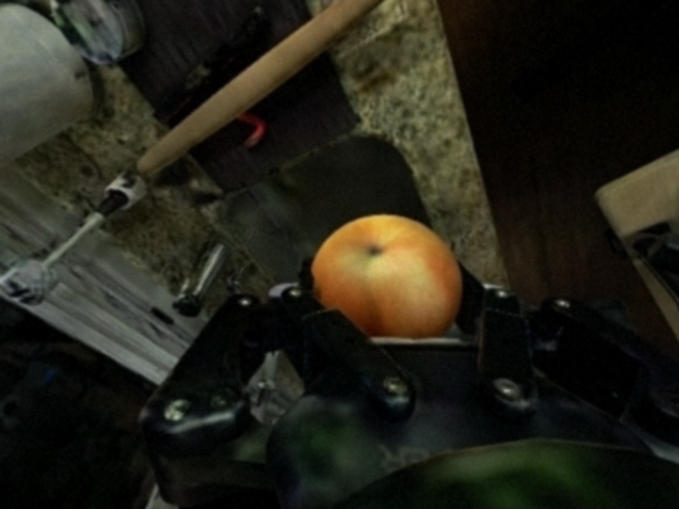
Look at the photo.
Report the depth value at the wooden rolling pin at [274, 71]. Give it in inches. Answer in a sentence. Measured from the camera, the wooden rolling pin at [274, 71] is 15.7 inches away.
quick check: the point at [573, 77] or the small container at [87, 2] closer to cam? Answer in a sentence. For the point at [573, 77] versus the small container at [87, 2], closer to the camera is the small container at [87, 2].
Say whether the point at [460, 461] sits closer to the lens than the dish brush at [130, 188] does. Yep
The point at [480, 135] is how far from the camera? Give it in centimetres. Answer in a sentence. From the lens, the point at [480, 135] is about 140.7 centimetres away.
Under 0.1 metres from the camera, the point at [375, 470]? Yep
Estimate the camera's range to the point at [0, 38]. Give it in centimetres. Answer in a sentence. The range from the camera to the point at [0, 38] is 34.1 centimetres.
